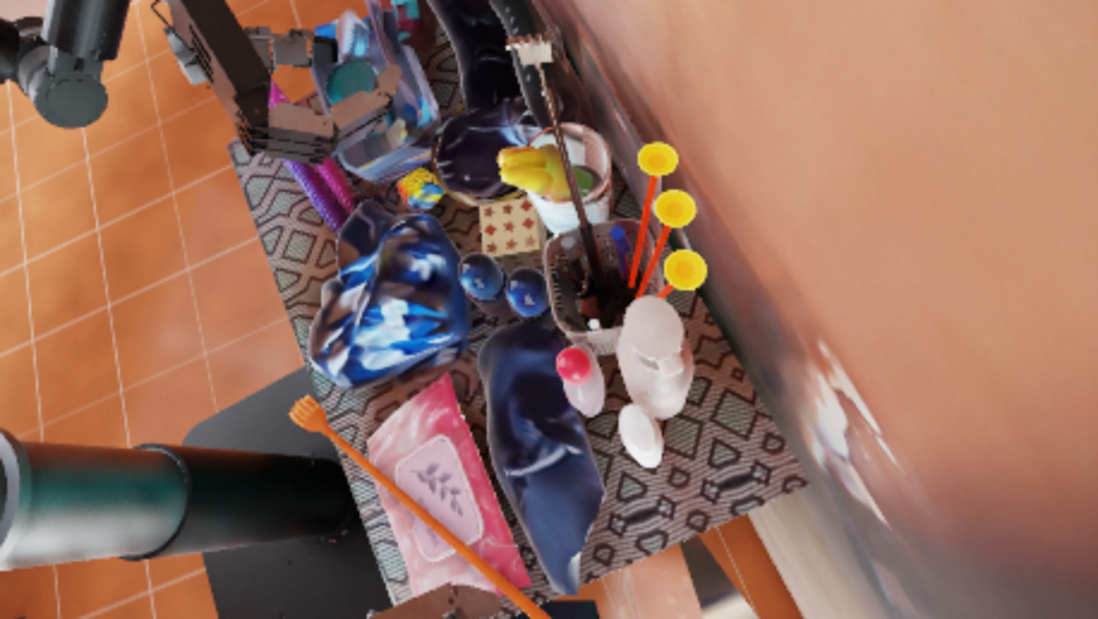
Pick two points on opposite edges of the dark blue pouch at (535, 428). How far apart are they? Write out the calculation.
True size ≈ 23.1 cm
Edge pixels: (508, 324), (577, 584)
Apparent size = sqrt((577 - 508)^2 + (584 - 324)^2) = 269 px
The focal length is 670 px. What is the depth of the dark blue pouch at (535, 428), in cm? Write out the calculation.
Distance = focal length * true size / apparent size = 670 * 23.1 / 269 = 57.5 cm
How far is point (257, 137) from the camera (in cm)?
61.8
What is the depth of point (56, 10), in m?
0.683
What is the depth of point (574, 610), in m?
1.232
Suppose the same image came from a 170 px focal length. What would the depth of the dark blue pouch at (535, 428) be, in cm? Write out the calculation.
Distance = focal length * true size / apparent size = 170 * 23.1 / 269 = 14.6 cm
